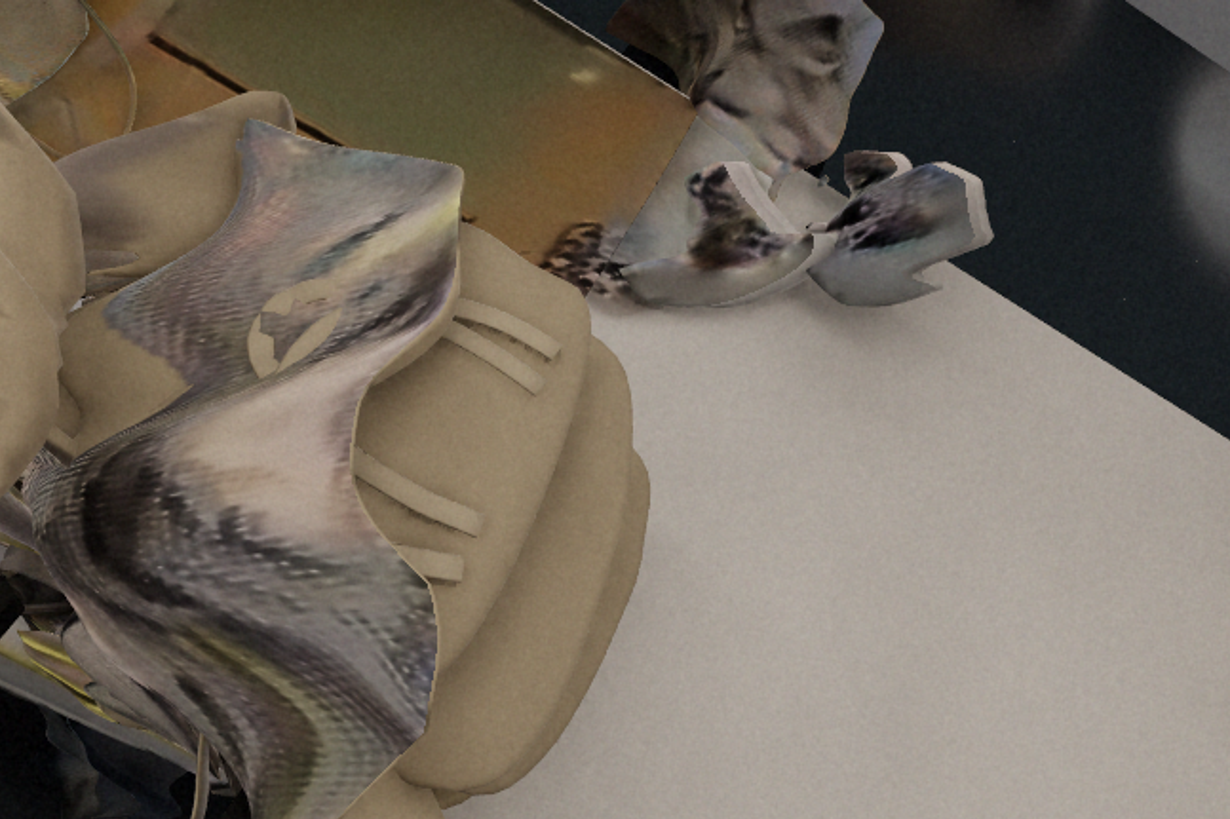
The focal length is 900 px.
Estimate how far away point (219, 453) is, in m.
0.456
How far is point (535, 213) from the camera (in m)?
1.171
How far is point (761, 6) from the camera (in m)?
1.386
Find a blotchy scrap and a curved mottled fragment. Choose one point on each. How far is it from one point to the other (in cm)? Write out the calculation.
Blotchy scrap: pixel (911, 234), depth: about 121.0 cm
Curved mottled fragment: pixel (746, 268), depth: about 120.6 cm
Offset in the image plane: about 22.9 cm
Depth offset = 121.0 - 120.6 = 0.4 cm
Distance = sqrt(offset in the image plane^2 + depth offset^2) = sqrt(22.9^2 + 0.4^2) = 22.9 cm
